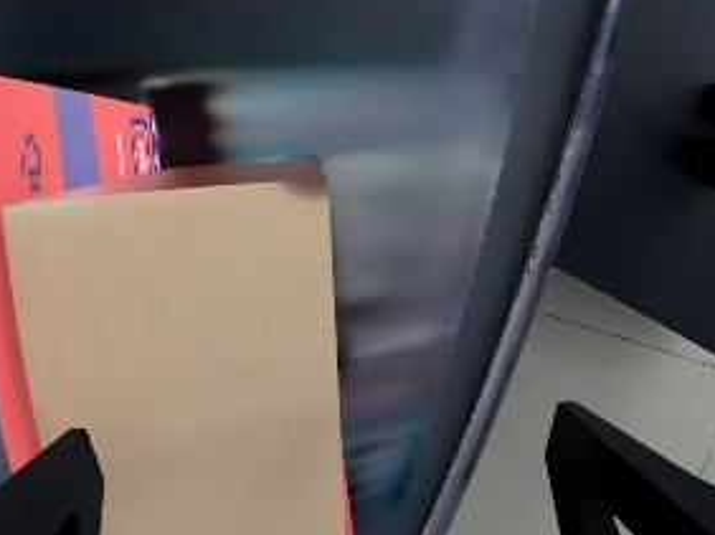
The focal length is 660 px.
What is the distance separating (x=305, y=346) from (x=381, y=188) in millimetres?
197

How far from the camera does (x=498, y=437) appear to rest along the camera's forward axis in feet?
4.14

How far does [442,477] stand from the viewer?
1.160ft

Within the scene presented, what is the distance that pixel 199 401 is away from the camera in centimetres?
13.8

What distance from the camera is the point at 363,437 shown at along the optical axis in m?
0.35

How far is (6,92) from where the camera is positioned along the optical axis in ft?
0.46

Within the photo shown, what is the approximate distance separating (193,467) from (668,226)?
0.98 metres

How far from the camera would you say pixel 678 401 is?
1288 millimetres

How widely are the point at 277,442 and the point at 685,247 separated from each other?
992 mm

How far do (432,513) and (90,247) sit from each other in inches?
11.20

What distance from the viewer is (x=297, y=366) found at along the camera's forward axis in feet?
0.45

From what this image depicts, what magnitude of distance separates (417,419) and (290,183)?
244 millimetres

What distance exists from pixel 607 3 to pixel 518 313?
17.2 cm

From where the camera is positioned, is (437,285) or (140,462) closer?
(140,462)

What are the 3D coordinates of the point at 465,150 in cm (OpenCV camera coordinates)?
(5.4, -5.8, 32.5)

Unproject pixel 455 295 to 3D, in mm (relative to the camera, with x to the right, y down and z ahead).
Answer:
(50, 14, 338)

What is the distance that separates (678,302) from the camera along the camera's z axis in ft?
3.23

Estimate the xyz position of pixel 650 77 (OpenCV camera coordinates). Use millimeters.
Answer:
(447, -291, 913)

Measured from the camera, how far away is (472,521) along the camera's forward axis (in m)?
1.30
